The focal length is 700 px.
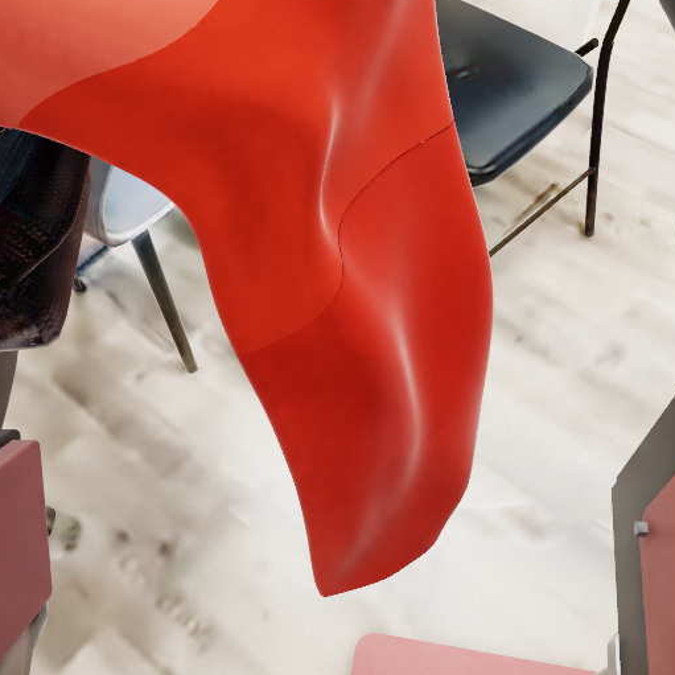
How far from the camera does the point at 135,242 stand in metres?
1.07

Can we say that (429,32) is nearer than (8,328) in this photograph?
Yes

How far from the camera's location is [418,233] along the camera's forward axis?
6.90 inches

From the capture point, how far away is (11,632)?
0.265 ft

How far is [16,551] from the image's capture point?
82mm

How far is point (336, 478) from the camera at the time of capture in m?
0.20

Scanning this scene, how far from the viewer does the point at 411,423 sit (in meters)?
0.20

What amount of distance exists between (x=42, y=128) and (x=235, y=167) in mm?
27

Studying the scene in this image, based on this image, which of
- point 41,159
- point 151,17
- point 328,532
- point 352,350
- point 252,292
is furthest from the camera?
point 328,532

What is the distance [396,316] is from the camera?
0.18 meters

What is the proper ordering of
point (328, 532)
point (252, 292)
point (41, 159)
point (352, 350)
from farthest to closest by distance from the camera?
1. point (328, 532)
2. point (41, 159)
3. point (352, 350)
4. point (252, 292)

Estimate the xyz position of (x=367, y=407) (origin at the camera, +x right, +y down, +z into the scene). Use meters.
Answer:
(0.008, 0.017, 0.175)

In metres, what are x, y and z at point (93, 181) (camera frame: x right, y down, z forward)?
(-0.305, -0.195, 0.882)

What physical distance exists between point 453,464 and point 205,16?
0.657ft

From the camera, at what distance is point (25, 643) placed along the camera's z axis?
0.68 metres

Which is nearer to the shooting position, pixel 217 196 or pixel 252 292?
pixel 217 196

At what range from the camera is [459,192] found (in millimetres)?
179

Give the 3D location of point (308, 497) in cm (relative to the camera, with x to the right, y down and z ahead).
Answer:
(-0.8, 4.7, 20.7)

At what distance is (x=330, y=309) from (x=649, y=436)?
25.0cm

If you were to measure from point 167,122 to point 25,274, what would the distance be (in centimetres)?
13.7

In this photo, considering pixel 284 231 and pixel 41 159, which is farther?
pixel 41 159

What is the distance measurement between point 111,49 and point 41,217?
0.422ft

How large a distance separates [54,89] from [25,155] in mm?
133
